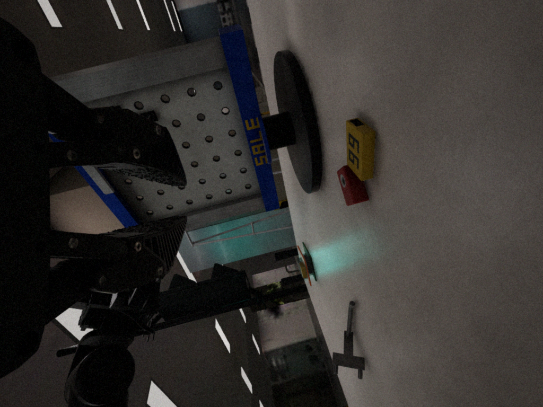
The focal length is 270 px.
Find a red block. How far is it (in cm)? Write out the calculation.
Position in the image: (356, 196)
Opposite edges: (346, 164), (358, 203)
Span in pixels = sqrt((358 - 346)**2 + (203 - 164)**2) = 41 px
True span ~ 2.4 cm
Depth = focal length * true span / span in pixels = 270 * 2.4 / 41 = 15.8 cm
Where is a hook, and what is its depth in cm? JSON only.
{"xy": [344, 360], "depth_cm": 29.0}
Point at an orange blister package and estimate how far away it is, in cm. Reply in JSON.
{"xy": [301, 266], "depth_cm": 50.3}
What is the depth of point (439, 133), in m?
0.090
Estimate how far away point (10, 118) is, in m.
0.061
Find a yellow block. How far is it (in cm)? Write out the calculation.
Position in the image: (361, 132)
Opposite edges: (360, 119), (360, 180)
Span in pixels = 180 - 119 = 61 px
True span ~ 3.2 cm
Depth = focal length * true span / span in pixels = 270 * 3.2 / 61 = 14.2 cm
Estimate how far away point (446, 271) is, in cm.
10.7
